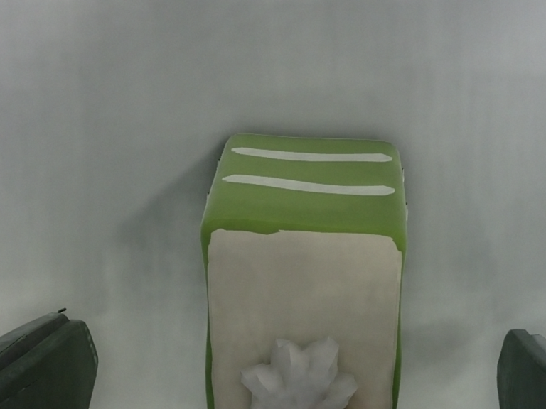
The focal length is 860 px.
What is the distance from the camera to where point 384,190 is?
0.12 m

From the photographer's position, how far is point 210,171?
148 millimetres

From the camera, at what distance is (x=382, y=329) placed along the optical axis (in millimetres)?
118

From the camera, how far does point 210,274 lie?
4.59 inches

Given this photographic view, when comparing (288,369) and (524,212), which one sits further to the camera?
(524,212)

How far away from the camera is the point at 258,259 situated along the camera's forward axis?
11.5cm

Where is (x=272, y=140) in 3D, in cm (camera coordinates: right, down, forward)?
(0.0, -1.0, 14.0)

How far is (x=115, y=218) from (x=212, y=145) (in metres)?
0.02

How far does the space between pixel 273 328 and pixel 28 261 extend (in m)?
0.06

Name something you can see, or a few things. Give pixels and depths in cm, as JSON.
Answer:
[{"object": "green striped cake", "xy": [296, 242], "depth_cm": 11.3}]

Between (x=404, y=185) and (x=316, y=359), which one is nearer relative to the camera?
(x=316, y=359)

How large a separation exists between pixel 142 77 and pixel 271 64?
0.069ft

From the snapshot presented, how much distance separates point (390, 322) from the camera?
0.387 feet

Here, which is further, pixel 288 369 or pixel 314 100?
pixel 314 100

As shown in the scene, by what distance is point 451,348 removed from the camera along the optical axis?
161 mm

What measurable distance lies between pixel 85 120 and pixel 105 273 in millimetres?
30

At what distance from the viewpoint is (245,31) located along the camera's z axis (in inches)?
5.39

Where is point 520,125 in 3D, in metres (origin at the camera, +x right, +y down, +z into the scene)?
(0.041, -0.013, 0.141)
